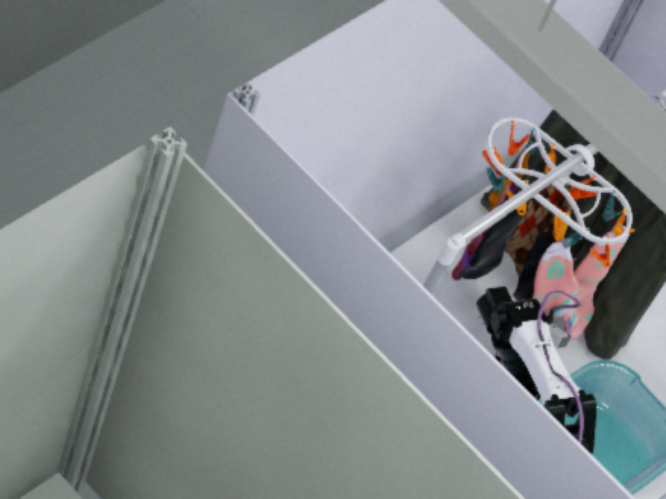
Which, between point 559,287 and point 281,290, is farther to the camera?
point 559,287

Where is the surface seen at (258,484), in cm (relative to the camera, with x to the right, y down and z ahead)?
(-12.1, 38.2, 393.5)

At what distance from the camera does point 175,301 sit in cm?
384.4

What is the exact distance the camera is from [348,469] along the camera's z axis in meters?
3.707

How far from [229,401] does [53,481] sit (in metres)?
0.570

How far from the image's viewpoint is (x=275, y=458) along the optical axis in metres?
3.855

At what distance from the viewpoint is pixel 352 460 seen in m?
3.684

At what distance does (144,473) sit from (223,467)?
0.265 metres

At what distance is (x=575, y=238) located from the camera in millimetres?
4323

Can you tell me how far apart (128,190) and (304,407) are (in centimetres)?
42.7

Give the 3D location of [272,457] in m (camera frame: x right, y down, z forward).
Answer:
(-0.097, 0.331, 3.859)

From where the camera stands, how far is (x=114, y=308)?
3.940 meters

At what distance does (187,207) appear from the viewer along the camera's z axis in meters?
3.679

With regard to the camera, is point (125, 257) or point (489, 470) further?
point (125, 257)

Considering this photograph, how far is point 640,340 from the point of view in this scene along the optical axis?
188.50 inches

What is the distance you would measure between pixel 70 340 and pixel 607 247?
3.271ft

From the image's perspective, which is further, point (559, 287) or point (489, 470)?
point (559, 287)
